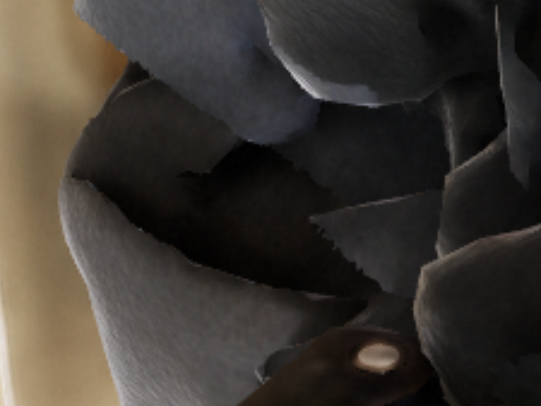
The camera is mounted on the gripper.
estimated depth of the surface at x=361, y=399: 11.4 centimeters
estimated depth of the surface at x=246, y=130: 21.1 centimeters
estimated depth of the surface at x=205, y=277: 19.6 centimeters
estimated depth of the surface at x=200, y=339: 20.0 centimeters
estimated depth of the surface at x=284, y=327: 18.9 centimeters
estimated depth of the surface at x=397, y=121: 18.8 centimeters
